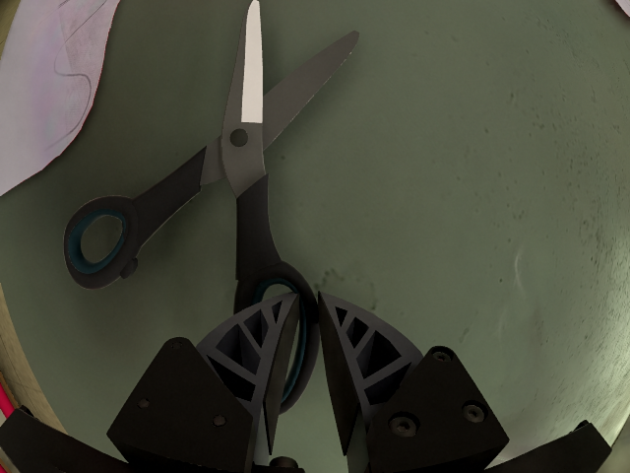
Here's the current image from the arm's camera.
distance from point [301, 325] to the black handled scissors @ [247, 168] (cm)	7
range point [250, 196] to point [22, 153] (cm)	23
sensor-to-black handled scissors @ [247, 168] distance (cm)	11
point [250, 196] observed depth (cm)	11
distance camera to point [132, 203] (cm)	11
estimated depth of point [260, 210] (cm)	11
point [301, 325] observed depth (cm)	11
